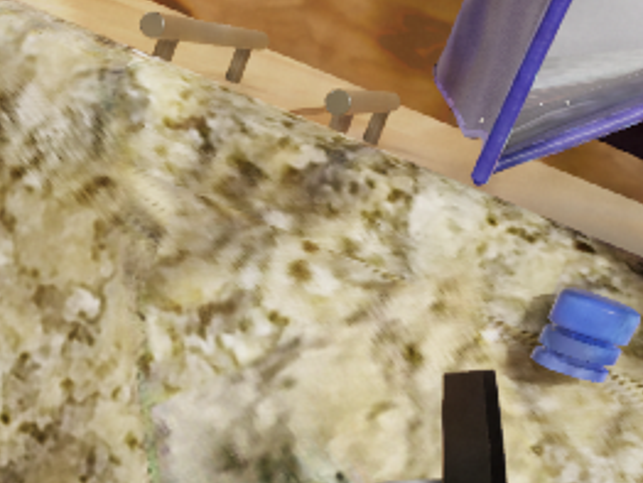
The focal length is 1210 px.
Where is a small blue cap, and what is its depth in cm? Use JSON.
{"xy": [602, 329], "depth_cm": 33.0}
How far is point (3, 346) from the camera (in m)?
0.37
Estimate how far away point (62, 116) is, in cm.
36.6
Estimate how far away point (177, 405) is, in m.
0.37
